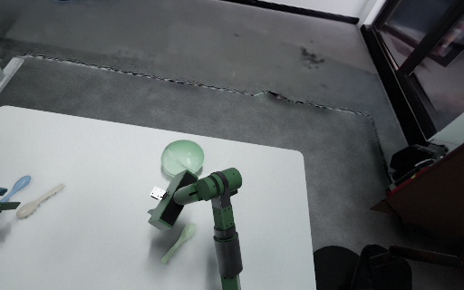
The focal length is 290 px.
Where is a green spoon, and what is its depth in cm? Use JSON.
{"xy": [190, 227], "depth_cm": 95.6}
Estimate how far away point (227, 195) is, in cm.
64.8
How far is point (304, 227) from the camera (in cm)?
103.2
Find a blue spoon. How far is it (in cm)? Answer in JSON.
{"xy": [21, 185], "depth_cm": 93.2}
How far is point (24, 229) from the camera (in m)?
0.872
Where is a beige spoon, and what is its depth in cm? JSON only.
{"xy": [32, 207], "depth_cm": 90.5}
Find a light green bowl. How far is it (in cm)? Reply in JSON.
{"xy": [172, 163], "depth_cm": 107.3}
